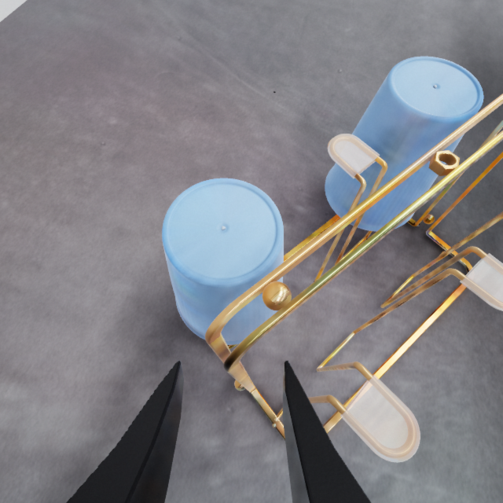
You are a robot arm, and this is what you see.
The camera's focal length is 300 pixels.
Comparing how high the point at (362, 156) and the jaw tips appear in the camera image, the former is higher.
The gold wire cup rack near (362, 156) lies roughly 13 cm from the fingertips.
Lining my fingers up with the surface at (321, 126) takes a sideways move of 9 cm right.
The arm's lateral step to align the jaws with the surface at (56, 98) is 25 cm left.
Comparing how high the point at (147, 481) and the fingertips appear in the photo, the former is lower.
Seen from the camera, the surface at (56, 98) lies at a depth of 40 cm.
